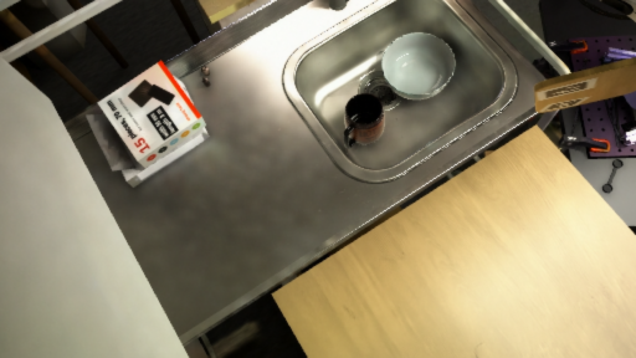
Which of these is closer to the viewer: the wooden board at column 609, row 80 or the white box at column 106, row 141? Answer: the wooden board
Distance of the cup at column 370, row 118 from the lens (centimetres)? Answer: 126.4 cm
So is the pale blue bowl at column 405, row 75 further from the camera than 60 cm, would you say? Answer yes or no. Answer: yes
